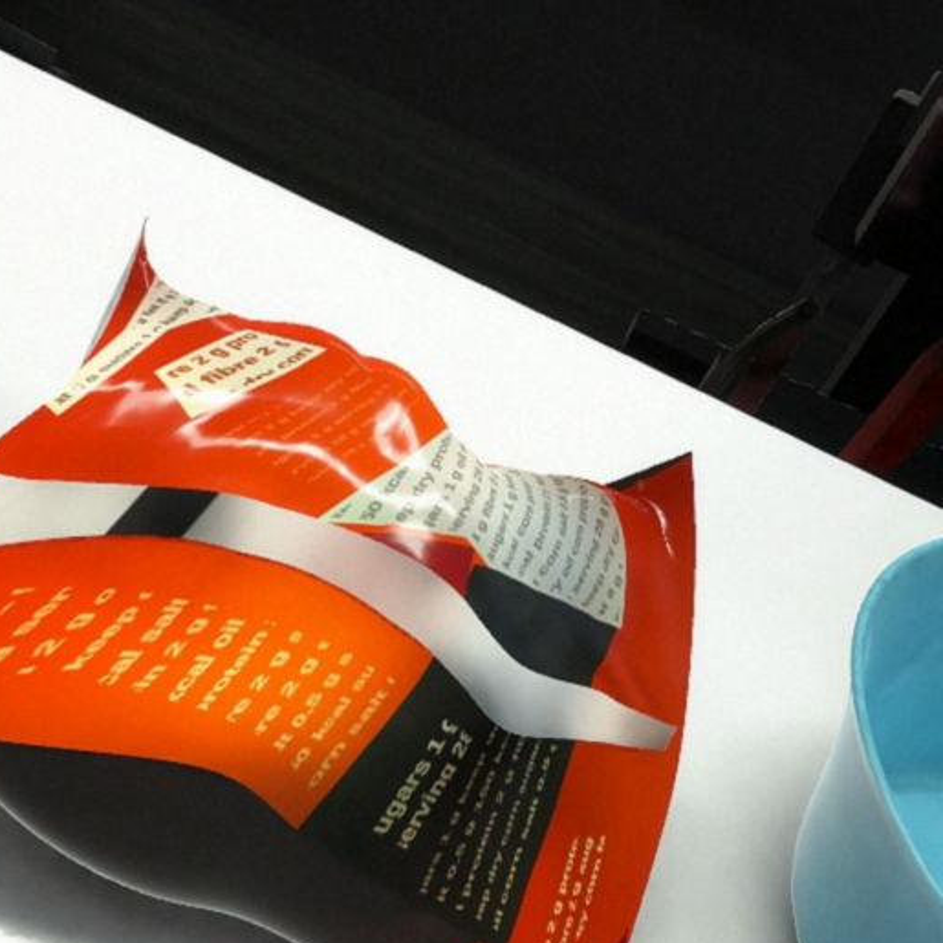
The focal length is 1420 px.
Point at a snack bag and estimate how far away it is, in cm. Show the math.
Position in the image: (467, 663)
Opposite edges: (190, 906), (418, 381)
Size in pixels = √((418 − 190)² + (906 − 381)²) = 572 px
Real size ≈ 10.7 cm
Distance = focal length × real size / size in pixels = 1420 × 10.7 / 572 = 26.6 cm
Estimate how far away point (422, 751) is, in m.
0.252
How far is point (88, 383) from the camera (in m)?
0.262
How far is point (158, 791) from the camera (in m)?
0.242
